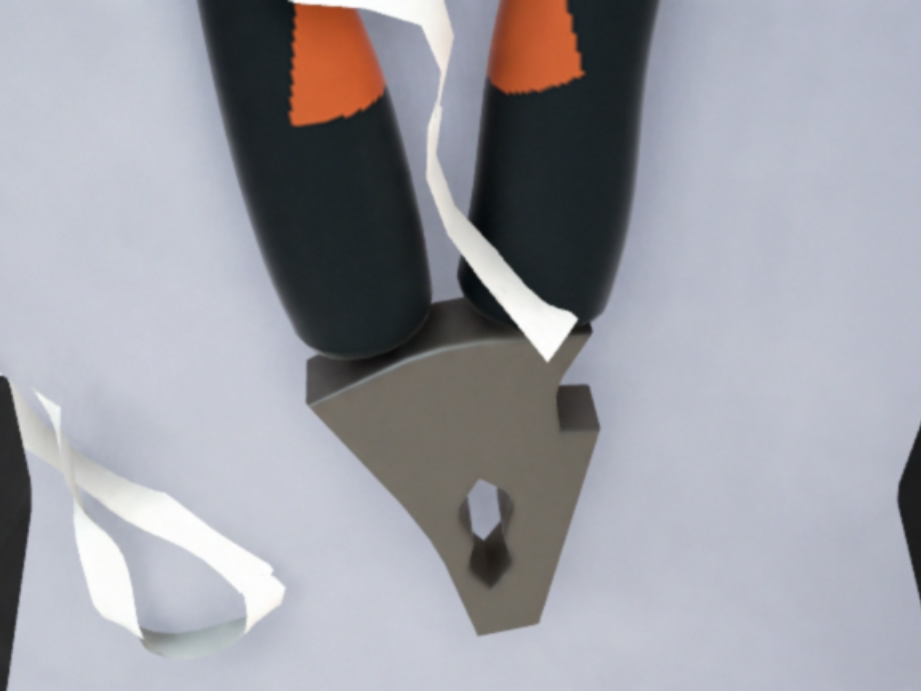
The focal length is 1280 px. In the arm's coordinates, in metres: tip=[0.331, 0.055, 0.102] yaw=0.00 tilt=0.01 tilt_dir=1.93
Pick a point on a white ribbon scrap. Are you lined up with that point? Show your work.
White ribbon scrap: at (235, 565)
Spot straight below the gripper: (437, 130)
Gap right in the image ≈ -0.029 m
Gap up in the image ≈ -0.090 m
Image right, in the arm's axes = (cos(yaw), sin(yaw)) = (cos(0.00), sin(0.00)) = (1.000, 0.000)
Image up, in the arm's axes = (-sin(yaw), cos(yaw)) = (0.000, 1.000)
Move = gap right * image right + gap up * image up = -0.029 * (1.000, 0.000) + (-0.090) * (0.000, 1.000) = (-0.029, -0.090) m
Goal = tip + move = (0.331, 0.055) + (-0.029, -0.090) = (0.302, -0.035) m
Length of the move = sqrt((-0.029)^2 + (-0.090)^2) = 0.095 m
Lined up (within 0.02 m)? 0.095 >= 0.02, so no
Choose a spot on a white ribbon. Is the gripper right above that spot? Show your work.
White ribbon: at (560, 322)
Spot straight below the gripper: (437, 130)
Gap right in the image ≈ 0.017 m
Gap up in the image ≈ -0.024 m
Image right, in the arm's axes = (cos(yaw), sin(yaw)) = (cos(0.00), sin(0.00)) = (1.000, 0.000)
Image up, in the arm's axes = (-sin(yaw), cos(yaw)) = (0.000, 1.000)
Move = gap right * image right + gap up * image up = 0.017 * (1.000, 0.000) + (-0.024) * (0.000, 1.000) = (0.017, -0.024) m
Goal = tip + move = (0.331, 0.055) + (0.017, -0.024) = (0.348, 0.031) m
Length of the move = sqrt(0.017^2 + (-0.024)^2) = 0.029 m
Lined up (within 0.02 m)? 0.029 >= 0.02, so no
